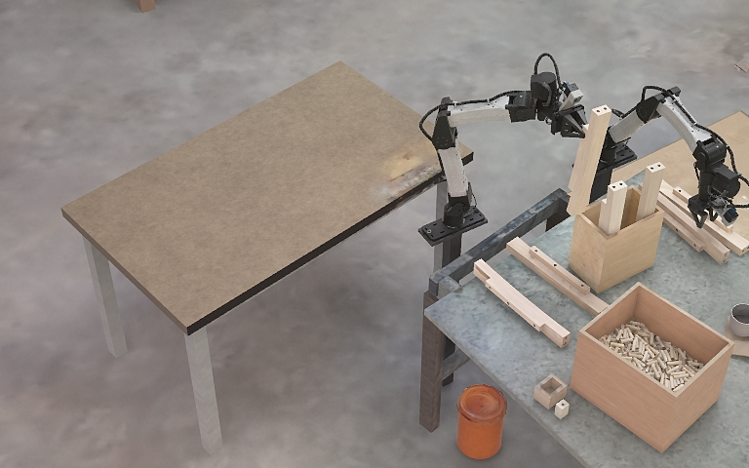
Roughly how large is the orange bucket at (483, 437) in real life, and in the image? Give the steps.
Real size ≈ 26.0 cm
Opposite edges: (481, 384), (481, 459)
Size in the image = 459 − 384 = 75 px
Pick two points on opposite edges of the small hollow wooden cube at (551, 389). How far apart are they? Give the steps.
Real size ≈ 8.4 cm
Opposite edges: (538, 400), (562, 381)
Size in the image = √((562 − 538)² + (400 − 381)²) = 31 px
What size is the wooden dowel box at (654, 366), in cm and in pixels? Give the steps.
Real size ≈ 40.6 cm
Opposite edges: (591, 321), (709, 406)
Size in the image = √((709 − 591)² + (406 − 321)²) = 145 px
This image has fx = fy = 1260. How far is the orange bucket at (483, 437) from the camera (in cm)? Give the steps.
Distance = focal length × real size ÷ size in the image = 1260 × 26.0 ÷ 75 = 436.8 cm
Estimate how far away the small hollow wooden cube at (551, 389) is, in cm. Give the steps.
Distance = focal length × real size ÷ size in the image = 1260 × 8.4 ÷ 31 = 341.4 cm
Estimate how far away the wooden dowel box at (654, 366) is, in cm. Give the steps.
Distance = focal length × real size ÷ size in the image = 1260 × 40.6 ÷ 145 = 352.8 cm
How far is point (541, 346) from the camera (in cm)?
360.9
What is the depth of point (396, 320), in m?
4.709
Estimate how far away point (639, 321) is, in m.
3.534
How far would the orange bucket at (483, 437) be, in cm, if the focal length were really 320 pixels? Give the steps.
Distance = focal length × real size ÷ size in the image = 320 × 26.0 ÷ 75 = 110.9 cm
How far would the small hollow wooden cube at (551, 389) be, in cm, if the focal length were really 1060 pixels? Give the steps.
Distance = focal length × real size ÷ size in the image = 1060 × 8.4 ÷ 31 = 287.2 cm
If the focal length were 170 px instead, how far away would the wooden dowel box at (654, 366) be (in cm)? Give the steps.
Distance = focal length × real size ÷ size in the image = 170 × 40.6 ÷ 145 = 47.6 cm
